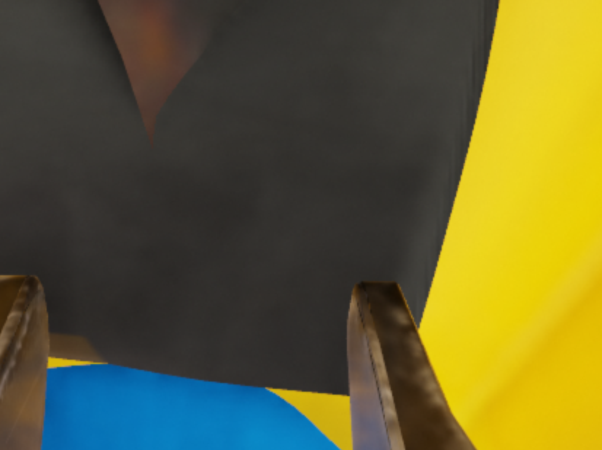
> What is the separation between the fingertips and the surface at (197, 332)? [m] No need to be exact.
It measures 0.06m.
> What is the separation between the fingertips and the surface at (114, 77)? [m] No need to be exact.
It measures 0.04m.
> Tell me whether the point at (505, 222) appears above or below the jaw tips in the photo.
In the photo, the point at (505, 222) is above the jaw tips.
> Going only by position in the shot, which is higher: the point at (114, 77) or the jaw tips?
The point at (114, 77) is higher in the shot.
